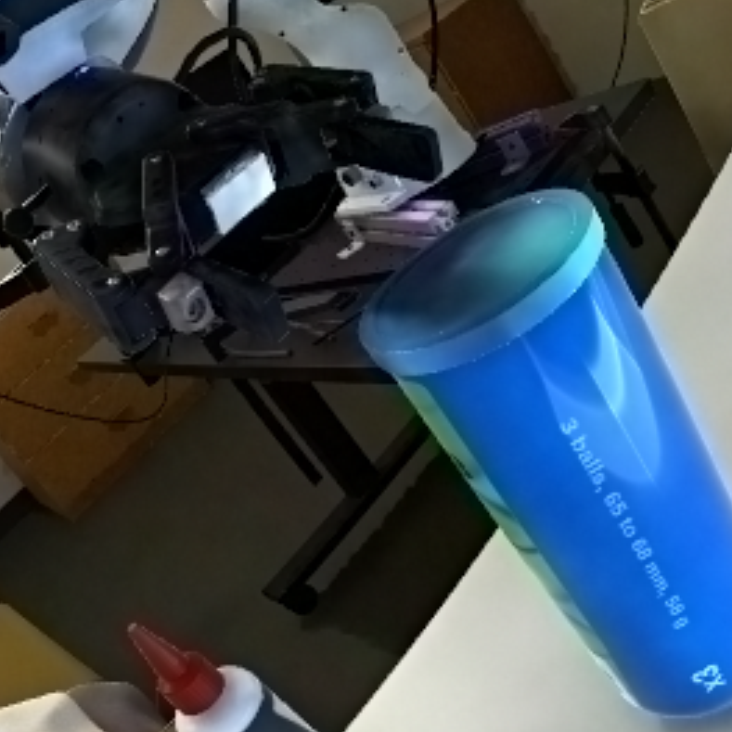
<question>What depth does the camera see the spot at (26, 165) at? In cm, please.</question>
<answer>It's 33.7 cm away.</answer>
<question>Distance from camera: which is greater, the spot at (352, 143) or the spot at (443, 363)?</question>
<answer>Probably the spot at (352, 143).</answer>
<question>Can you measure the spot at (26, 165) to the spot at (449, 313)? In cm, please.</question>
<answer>Best guess: 21.3 cm.</answer>
